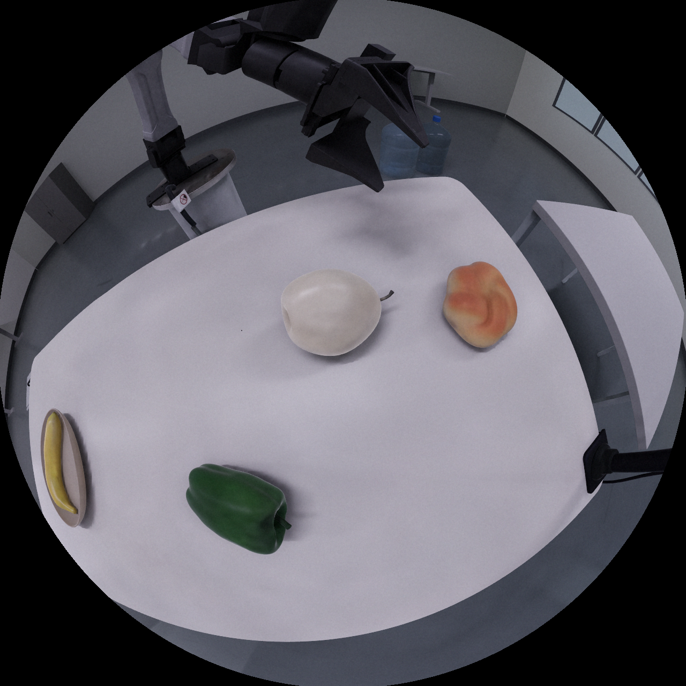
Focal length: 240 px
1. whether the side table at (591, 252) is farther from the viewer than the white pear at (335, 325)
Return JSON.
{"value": true}
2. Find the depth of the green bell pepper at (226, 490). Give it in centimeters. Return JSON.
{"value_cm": 14.3}
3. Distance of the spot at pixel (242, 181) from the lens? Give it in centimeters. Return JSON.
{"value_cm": 151.3}
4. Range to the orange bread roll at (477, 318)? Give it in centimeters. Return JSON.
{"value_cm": 20.6}
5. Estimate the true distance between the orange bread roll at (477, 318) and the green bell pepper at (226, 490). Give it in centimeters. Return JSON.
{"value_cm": 26.6}
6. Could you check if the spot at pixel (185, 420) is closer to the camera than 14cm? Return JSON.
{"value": false}
